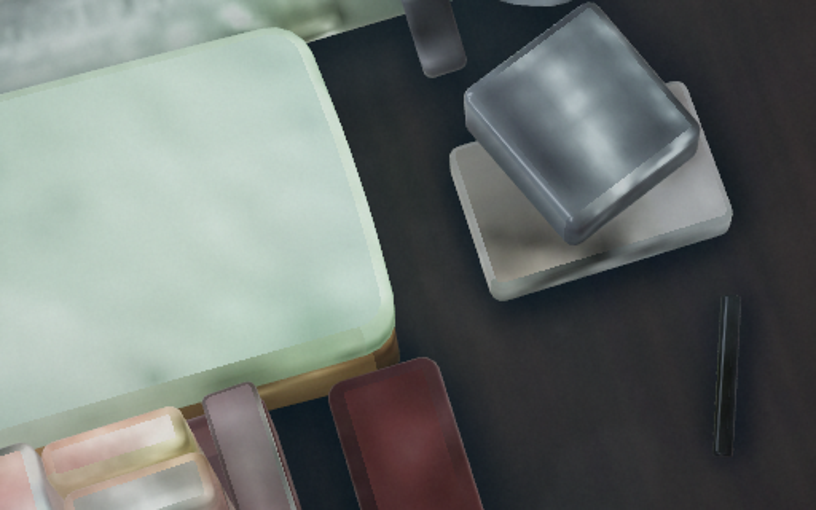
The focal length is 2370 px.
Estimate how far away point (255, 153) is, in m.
0.579
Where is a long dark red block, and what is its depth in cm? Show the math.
Pixel: (431, 459)
Edges: (347, 464), (458, 430)
Span in the image = √((458 − 347)² + (464 − 430)²) = 116 px
True span ≈ 2.8 cm
Depth = focal length × true span / span in the image = 2370 × 2.8 / 116 = 57.2 cm
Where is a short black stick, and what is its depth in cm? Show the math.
Pixel: (733, 309)
Edges: (722, 457), (731, 294)
Span in the image = √((731 − 722)² + (457 − 294)²) = 163 px
True span ≈ 4.2 cm
Depth = focal length × true span / span in the image = 2370 × 4.2 / 163 = 61.1 cm
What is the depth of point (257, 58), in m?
0.587
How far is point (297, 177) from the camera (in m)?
0.576
